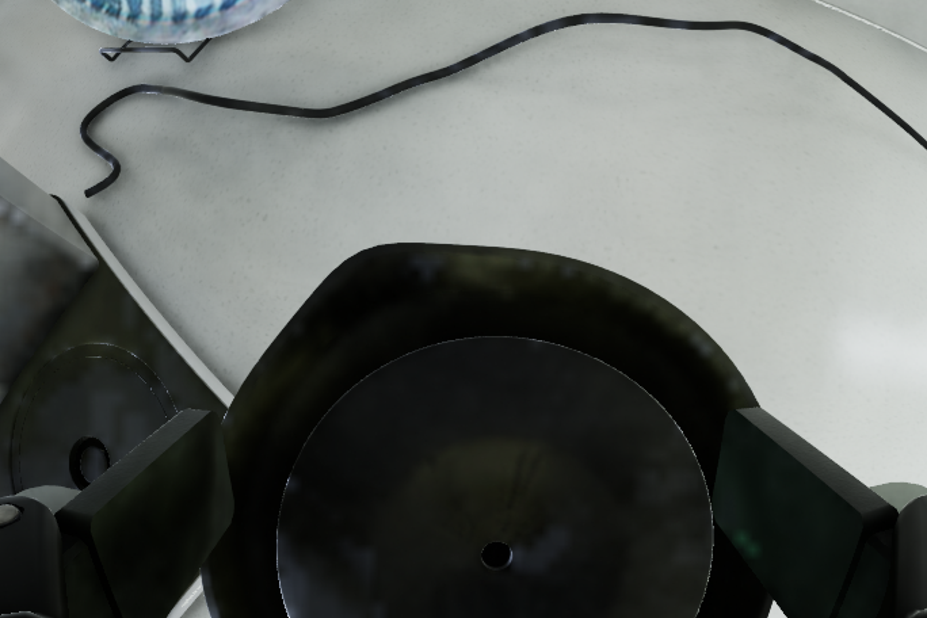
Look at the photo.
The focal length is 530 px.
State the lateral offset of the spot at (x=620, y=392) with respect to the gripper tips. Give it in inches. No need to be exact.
right: 1
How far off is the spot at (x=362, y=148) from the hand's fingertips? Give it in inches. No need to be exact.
11
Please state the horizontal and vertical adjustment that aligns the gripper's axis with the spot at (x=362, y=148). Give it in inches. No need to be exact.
left: 3 and up: 3
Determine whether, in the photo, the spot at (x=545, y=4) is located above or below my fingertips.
above
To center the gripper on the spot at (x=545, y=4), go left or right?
right
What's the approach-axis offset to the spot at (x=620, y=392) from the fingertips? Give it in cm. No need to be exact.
1
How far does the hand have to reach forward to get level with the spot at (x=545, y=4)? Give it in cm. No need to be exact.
31
